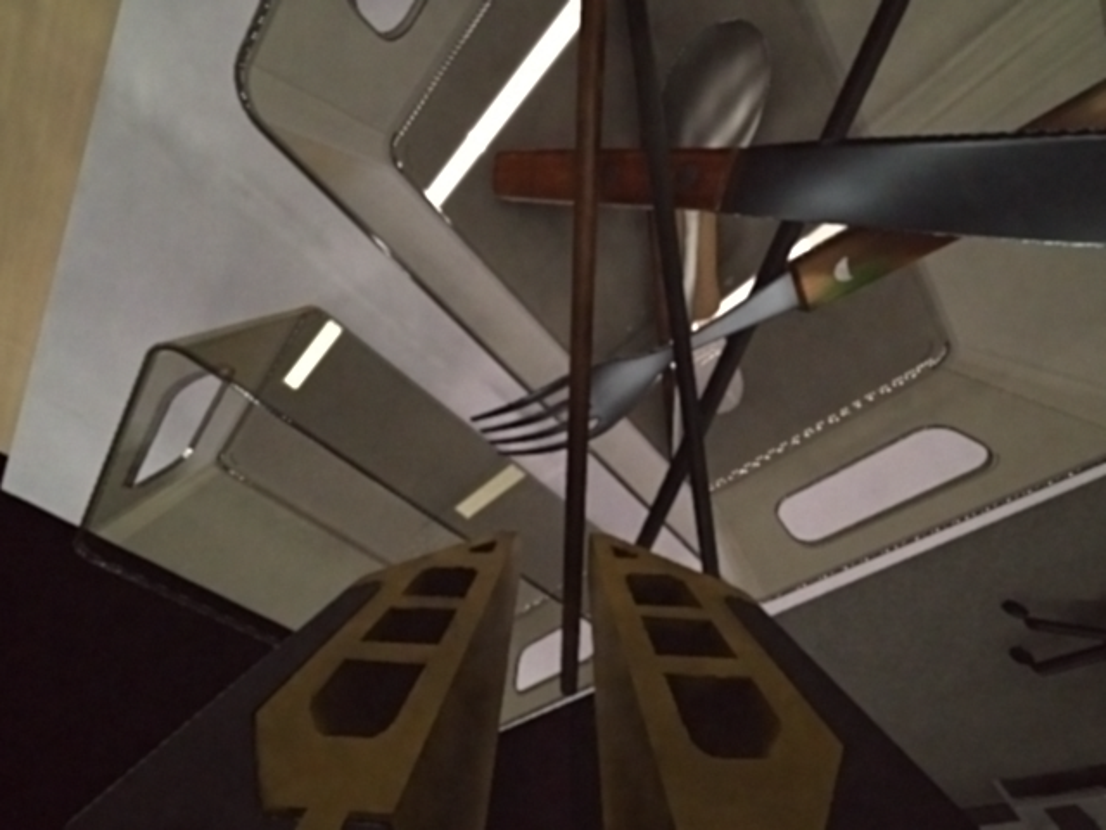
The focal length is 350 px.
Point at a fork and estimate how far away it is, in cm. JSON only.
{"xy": [856, 256], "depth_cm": 8.2}
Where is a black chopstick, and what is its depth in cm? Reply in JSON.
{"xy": [676, 312], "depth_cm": 9.3}
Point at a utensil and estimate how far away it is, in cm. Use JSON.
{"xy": [705, 263], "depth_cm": 14.9}
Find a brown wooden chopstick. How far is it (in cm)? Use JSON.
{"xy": [571, 583], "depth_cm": 8.8}
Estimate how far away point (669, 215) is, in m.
0.093
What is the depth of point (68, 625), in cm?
73.1
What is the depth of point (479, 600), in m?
0.057
